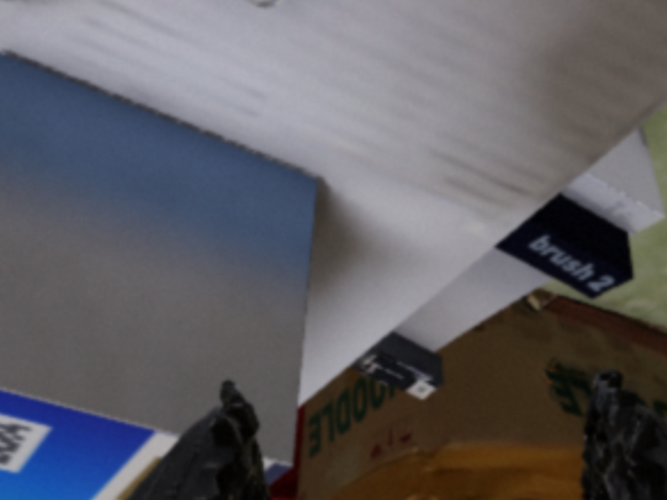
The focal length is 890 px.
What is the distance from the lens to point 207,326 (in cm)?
18.0

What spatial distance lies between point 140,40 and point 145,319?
0.193 ft

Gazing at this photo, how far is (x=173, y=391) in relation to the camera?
170 millimetres

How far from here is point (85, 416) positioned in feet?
0.527

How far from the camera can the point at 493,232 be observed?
234 mm

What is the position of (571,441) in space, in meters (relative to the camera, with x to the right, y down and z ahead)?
(0.286, 0.226, 1.086)

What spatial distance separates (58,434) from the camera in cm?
16.7

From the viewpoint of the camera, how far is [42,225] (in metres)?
0.174

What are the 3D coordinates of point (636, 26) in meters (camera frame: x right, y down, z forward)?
(0.063, -0.046, 0.176)

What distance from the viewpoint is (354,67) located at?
0.190 meters

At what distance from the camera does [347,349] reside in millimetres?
284

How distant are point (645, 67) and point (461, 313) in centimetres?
60.5

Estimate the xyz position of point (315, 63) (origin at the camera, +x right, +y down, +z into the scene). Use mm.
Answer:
(-4, -40, 189)

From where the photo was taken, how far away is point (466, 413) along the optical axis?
1.047 m

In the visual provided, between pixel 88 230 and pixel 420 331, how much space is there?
2.120ft

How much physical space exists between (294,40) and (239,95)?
0.021 meters

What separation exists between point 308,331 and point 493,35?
0.411ft
